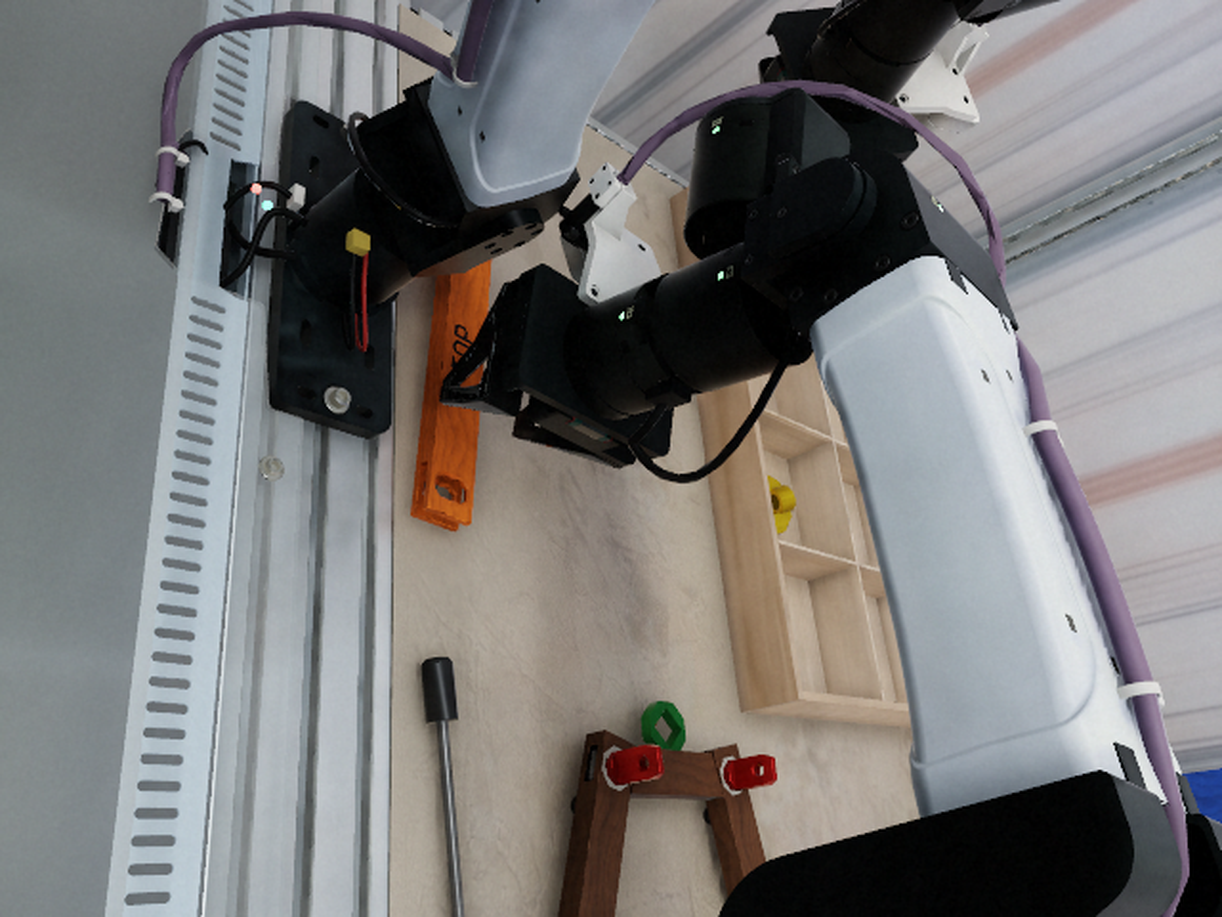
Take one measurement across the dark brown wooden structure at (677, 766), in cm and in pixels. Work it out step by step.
Physical span ~ 5.4 cm
Endpoints: (676, 798), (679, 710)
Span in pixels = sqrt((679 - 676)**2 + (798 - 710)**2) = 88 px
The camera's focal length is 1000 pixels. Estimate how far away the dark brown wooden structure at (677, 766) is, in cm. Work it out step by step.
Depth = focal length * physical span / span in pixels = 1000 * 5.4 / 88 = 61.4 cm
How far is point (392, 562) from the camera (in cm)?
53.4
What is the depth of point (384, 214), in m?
0.51
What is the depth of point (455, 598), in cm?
55.5
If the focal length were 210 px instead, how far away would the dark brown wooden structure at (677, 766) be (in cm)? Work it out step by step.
Depth = focal length * physical span / span in pixels = 210 * 5.4 / 88 = 12.9 cm
